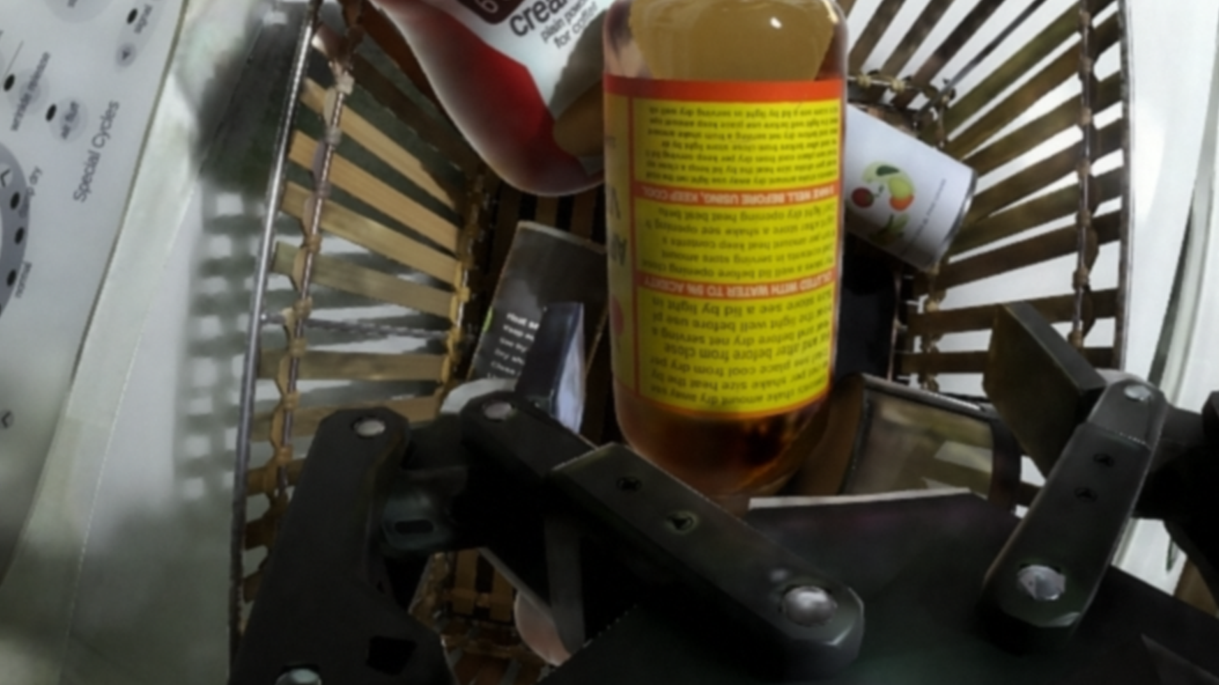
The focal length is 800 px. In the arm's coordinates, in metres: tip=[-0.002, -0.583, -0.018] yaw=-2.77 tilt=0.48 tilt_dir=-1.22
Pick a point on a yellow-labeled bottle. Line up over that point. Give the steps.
Yellow-labeled bottle: at (700, 115)
Where the gripper would land: (759, 319)
Offset right in the image ≈ -0.018 m
Offset up in the image ≈ 0.050 m
Image right, in the arm's axes = (cos(yaw), sin(yaw)) = (cos(-2.77), sin(-2.77)) = (-0.932, -0.363)
Image up, in the arm's axes = (-sin(yaw), cos(yaw)) = (0.363, -0.932)
Move = offset right × image right + offset up × image up = -0.018 × (-0.932, -0.363) + 0.050 × (0.363, -0.932) = (0.035, -0.040) m
Target = tip + move = (-0.002, -0.583) + (0.035, -0.040) = (0.033, -0.623) m
Distance to move = √(0.035² + (-0.040)²) = 0.053 m
Lined up before moving (within 0.02 m)? 0.053 ≥ 0.02, so no
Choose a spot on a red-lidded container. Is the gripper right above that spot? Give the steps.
Red-lidded container: at (545, 6)
Where the gripper would land: (759, 319)
Offset right in the image ≈ -0.059 m
Offset up in the image ≈ 0.084 m
Image right, in the arm's axes = (cos(yaw), sin(yaw)) = (cos(-2.77), sin(-2.77)) = (-0.932, -0.363)
Image up, in the arm's axes = (-sin(yaw), cos(yaw)) = (0.363, -0.932)
Move = offset right × image right + offset up × image up = -0.059 × (-0.932, -0.363) + 0.084 × (0.363, -0.932) = (0.085, -0.057) m
Target = tip + move = (-0.002, -0.583) + (0.085, -0.057) = (0.083, -0.640) m
Distance to move = √(0.085² + (-0.057)²) = 0.102 m
Lined up (within 0.02 m)? 0.102 ≥ 0.02, so no
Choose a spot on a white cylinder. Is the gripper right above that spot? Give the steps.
White cylinder: at (932, 199)
Where the gripper would land: (759, 319)
Offset right in the image ≈ 0.064 m
Offset up in the image ≈ 0.040 m
Image right, in the arm's axes = (cos(yaw), sin(yaw)) = (cos(-2.77), sin(-2.77)) = (-0.932, -0.363)
Image up, in the arm's axes = (-sin(yaw), cos(yaw)) = (0.363, -0.932)
Move = offset right × image right + offset up × image up = 0.064 × (-0.932, -0.363) + 0.040 × (0.363, -0.932) = (-0.045, -0.061) m
Target = tip + move = (-0.002, -0.583) + (-0.045, -0.061) = (-0.047, -0.644) m
Distance to move = √((-0.045)² + (-0.061)²) = 0.076 m
Lined up (within 0.02 m)? 0.076 ≥ 0.02, so no
